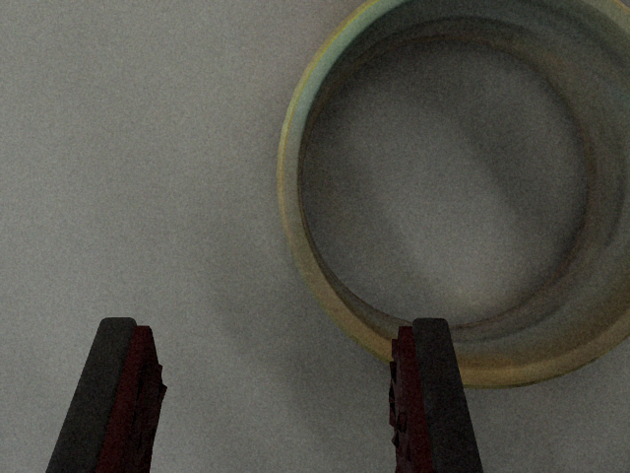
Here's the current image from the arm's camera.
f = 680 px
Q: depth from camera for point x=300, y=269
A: approx. 5.9 in
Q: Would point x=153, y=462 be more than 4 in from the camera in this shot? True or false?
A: true
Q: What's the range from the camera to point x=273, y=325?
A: approx. 8.0 in
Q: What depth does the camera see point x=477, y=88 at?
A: approx. 7.9 in
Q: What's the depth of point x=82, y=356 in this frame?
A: approx. 8.0 in
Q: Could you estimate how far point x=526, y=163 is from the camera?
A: approx. 7.9 in
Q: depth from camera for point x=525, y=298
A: approx. 8.0 in
